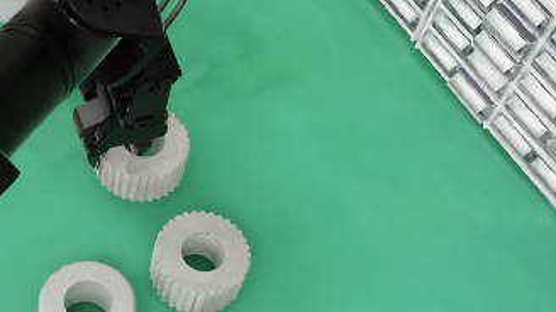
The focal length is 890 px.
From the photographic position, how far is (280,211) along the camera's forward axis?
1104mm

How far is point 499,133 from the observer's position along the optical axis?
1240mm

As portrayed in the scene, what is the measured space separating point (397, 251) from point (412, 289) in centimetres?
5.2

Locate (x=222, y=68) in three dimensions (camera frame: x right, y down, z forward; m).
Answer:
(-0.075, -0.119, 1.221)

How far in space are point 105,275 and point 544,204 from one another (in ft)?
1.982

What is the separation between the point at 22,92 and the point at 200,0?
0.655 meters

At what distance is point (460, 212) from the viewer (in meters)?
1.164

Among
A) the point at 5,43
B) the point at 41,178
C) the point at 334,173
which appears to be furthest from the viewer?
the point at 334,173

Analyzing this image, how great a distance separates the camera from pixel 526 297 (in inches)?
43.64

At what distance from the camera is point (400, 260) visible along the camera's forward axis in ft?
3.613

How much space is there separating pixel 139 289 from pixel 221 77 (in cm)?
34.3

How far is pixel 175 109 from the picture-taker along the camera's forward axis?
1.160 m

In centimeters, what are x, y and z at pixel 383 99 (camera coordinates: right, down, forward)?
(14.7, -7.9, 125.2)

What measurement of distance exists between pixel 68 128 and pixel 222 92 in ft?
0.700

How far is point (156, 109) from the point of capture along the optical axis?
85.0cm

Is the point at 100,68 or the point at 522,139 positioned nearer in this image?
the point at 100,68

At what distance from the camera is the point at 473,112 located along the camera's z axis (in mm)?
1253

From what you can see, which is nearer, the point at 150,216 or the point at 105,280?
the point at 105,280

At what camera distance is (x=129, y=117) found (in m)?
0.845

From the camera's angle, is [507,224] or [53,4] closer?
[53,4]

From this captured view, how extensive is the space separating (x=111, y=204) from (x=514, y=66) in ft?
1.776

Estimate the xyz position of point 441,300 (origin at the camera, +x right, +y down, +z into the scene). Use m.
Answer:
(0.198, 0.175, 1.079)

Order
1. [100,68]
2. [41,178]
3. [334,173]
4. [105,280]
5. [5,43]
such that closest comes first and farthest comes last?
[5,43] < [100,68] < [105,280] < [41,178] < [334,173]
